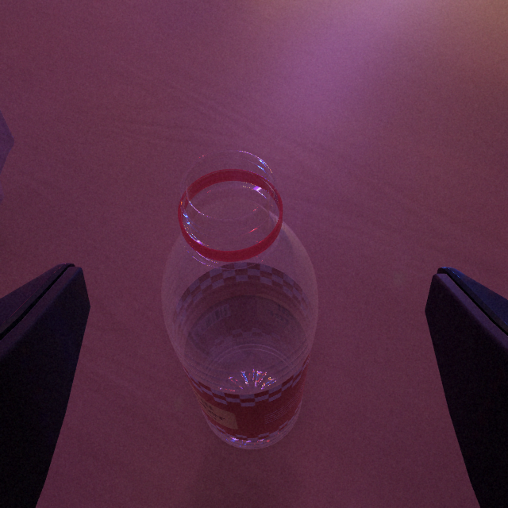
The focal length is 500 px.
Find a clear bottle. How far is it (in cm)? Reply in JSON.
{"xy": [253, 291], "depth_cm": 15.7}
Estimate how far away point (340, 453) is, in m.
0.311
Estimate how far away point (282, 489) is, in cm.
30.2
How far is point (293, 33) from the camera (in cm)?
53.6
